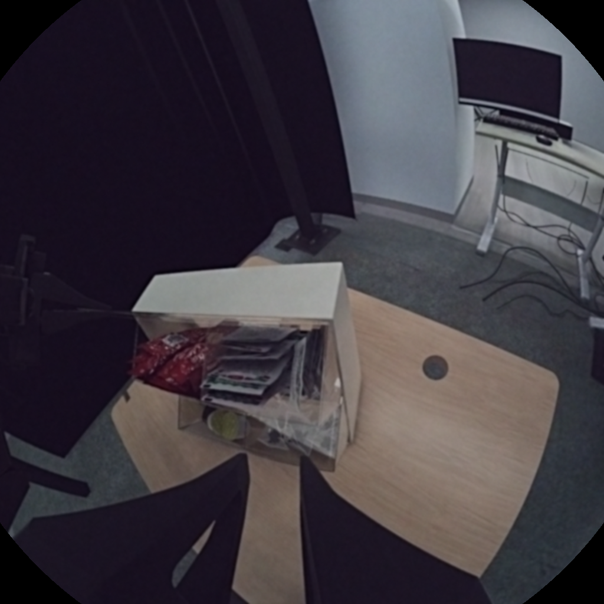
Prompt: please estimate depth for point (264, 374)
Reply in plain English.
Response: Along the camera's viewing axis, point (264, 374) is 9.7 inches out.

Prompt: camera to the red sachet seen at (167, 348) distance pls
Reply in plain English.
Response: The depth of the red sachet seen at (167, 348) is 11.3 inches.

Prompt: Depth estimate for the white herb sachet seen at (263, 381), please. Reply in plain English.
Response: The white herb sachet seen at (263, 381) has a depth from the camera of 9.2 inches.

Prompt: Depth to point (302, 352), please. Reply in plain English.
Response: The distance between the camera and point (302, 352) comes out to 9.2 inches.

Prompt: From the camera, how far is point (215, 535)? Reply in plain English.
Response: The depth at point (215, 535) is 2.1 inches.

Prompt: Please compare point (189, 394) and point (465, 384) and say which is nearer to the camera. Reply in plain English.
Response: Looking at point (189, 394) and point (465, 384), what sits nearer the lens is point (189, 394).

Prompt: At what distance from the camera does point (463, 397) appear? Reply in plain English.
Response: Looking through the camera, point (463, 397) is about 13.4 inches away.

